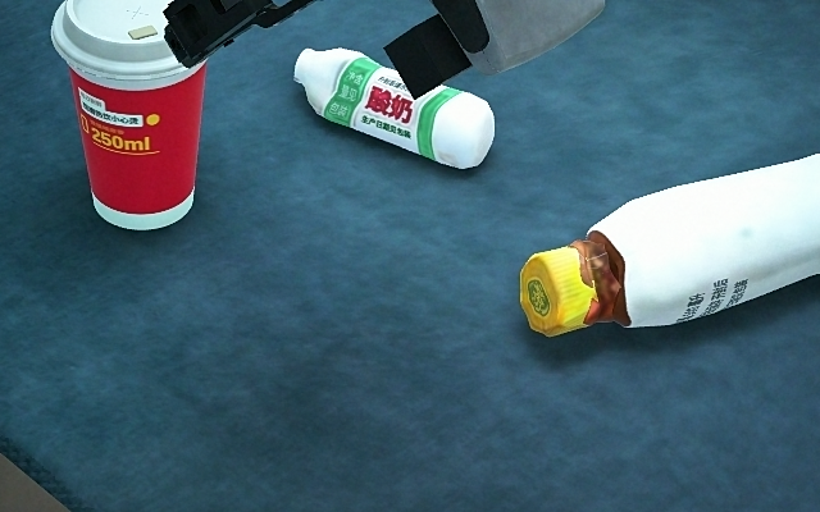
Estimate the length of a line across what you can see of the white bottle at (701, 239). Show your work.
Real size ≈ 6.7 cm
Endpoints: (688, 184), (718, 310)
Size in the image = √((718 − 688)² + (310 − 184)²) = 130 px
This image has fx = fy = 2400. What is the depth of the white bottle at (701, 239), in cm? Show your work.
Depth = focal length × real size ÷ size in the image = 2400 × 6.7 ÷ 130 = 123.7 cm
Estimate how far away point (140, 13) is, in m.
1.219
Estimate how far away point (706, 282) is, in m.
1.206
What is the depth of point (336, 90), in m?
1.339
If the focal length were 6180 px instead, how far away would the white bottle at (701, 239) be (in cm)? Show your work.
Depth = focal length × real size ÷ size in the image = 6180 × 6.7 ÷ 130 = 318.5 cm
